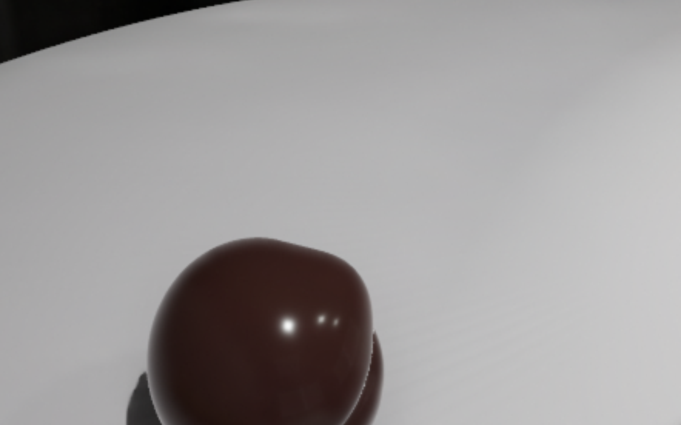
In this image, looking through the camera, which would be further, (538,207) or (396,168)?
(396,168)

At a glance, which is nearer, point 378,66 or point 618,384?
point 618,384

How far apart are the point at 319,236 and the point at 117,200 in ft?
0.30

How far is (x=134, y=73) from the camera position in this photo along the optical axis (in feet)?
1.13

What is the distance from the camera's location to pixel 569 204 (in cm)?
20.9

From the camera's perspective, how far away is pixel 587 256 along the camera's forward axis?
18.1 centimetres

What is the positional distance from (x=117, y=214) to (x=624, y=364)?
7.29 inches

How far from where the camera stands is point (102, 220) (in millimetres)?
195

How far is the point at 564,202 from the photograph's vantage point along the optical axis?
0.21m

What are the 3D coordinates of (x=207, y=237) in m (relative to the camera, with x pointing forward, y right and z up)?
(0.187, -0.052, -0.010)

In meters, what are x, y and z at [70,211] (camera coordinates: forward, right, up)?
(0.200, -0.114, 0.000)

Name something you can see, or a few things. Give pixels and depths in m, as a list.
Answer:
- dark red plum (308, 379): 0.084 m

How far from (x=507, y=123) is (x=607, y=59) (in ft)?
0.47

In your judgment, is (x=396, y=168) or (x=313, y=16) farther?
(x=313, y=16)

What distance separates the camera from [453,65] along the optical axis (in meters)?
0.35

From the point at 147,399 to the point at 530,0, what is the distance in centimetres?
52.7

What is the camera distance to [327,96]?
1.005ft

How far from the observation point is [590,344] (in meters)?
0.15
